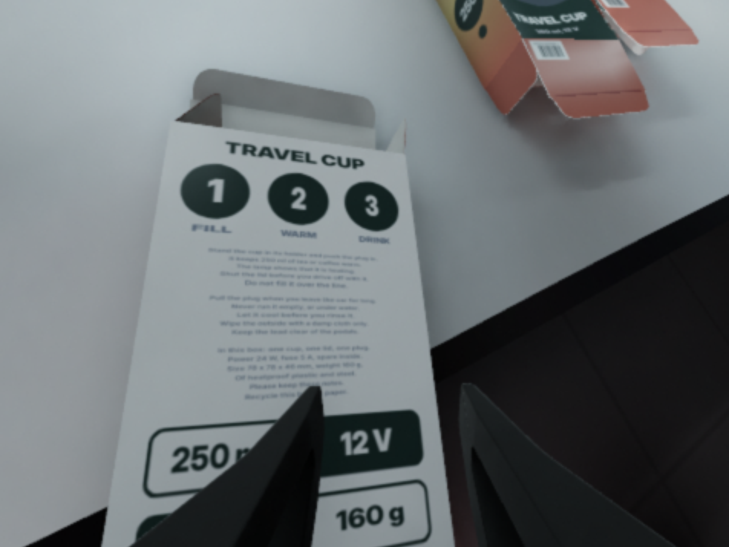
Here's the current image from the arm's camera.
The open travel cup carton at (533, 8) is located 37 cm from the end effector's fingertips.
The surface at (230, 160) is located 13 cm from the end effector's fingertips.
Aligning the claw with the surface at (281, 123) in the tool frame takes 7 cm to the left and 5 cm up.
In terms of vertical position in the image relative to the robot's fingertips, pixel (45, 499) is further down.
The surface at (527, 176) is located 27 cm from the end effector's fingertips.
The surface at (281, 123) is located 20 cm from the end effector's fingertips.
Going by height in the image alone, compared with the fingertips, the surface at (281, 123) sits higher.
